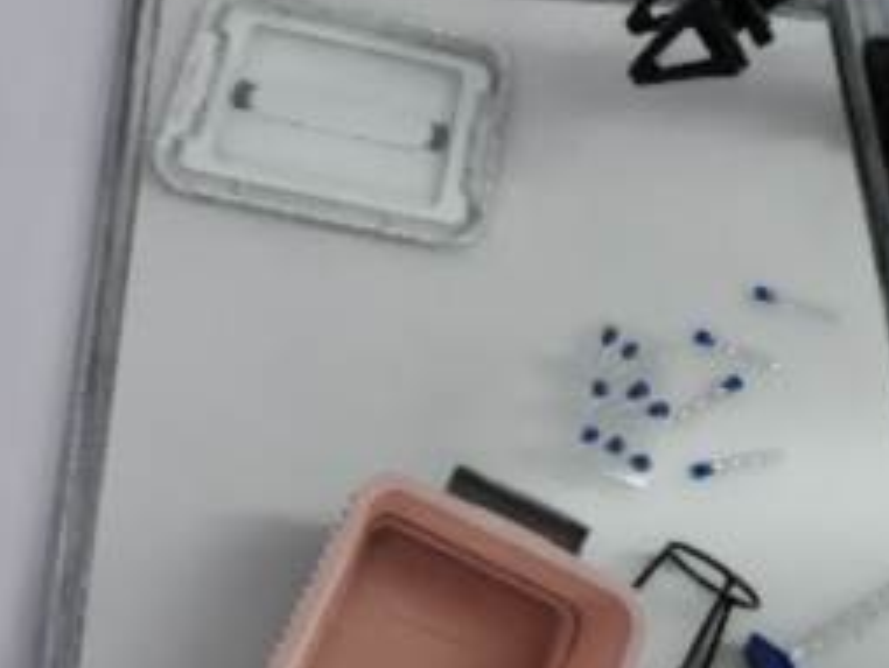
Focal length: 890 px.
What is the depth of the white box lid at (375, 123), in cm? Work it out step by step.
Actual span ≈ 30.2 cm
Edge pixels: (179, 79), (496, 150)
Span in the image = √((496 - 179)² + (150 - 79)²) = 325 px
Depth = focal length · actual span / span in the image = 890 · 30.2 / 325 = 82.7 cm
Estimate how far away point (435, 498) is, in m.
0.595
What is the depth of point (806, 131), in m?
0.934
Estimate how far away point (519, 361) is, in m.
0.791
